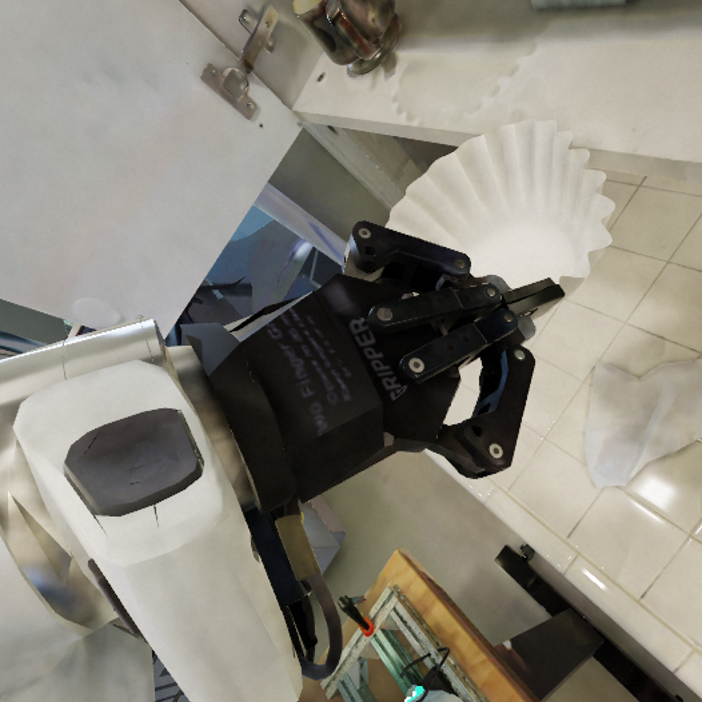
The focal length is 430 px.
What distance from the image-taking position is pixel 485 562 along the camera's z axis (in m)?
1.524

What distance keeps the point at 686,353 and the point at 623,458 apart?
0.175m

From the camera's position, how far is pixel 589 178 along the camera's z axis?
0.745 ft

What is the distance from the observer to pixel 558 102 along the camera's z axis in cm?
29.6

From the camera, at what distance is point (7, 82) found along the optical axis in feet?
1.408

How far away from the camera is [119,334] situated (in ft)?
0.427

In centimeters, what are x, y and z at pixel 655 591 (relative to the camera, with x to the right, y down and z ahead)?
(40.1, 31.7, 51.6)

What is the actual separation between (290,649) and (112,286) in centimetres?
57.9

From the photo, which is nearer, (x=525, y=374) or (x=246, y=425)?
(x=246, y=425)

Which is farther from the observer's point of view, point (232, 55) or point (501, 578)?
point (501, 578)

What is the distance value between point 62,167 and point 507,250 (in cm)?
46.9

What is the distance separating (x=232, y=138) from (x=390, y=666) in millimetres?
939

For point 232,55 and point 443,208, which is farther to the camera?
point 232,55

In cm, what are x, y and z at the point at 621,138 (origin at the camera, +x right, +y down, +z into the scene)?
(16.5, -12.9, 25.7)

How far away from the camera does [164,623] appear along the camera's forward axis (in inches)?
2.72

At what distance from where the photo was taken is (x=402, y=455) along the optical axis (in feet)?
6.300

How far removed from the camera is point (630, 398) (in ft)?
1.986

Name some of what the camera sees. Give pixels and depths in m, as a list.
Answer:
- metal cup (347, 11): 0.412 m
- crumpled white sheet (671, 401): 0.559 m
